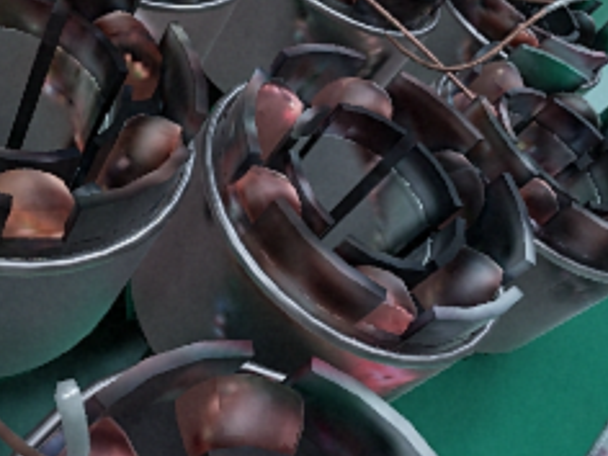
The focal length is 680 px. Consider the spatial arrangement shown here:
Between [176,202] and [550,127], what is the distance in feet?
0.265

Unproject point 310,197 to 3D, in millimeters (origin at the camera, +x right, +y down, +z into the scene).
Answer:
(0, -4, 79)

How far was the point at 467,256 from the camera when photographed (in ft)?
0.287

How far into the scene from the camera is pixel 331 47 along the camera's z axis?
0.303 feet

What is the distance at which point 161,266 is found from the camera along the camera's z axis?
0.286 feet

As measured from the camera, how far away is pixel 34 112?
86mm

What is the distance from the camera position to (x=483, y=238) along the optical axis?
9.7 centimetres

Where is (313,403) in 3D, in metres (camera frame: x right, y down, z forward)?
(0.000, 0.016, 0.065)

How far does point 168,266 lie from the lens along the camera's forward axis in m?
0.085

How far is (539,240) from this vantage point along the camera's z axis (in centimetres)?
10.5

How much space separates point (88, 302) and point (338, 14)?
2.59 inches

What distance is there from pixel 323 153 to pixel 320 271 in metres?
0.031

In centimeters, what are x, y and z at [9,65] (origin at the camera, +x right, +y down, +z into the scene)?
(-3.7, -2.0, 8.0)

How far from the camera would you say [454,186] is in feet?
0.313

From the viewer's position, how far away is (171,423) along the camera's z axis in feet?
0.206
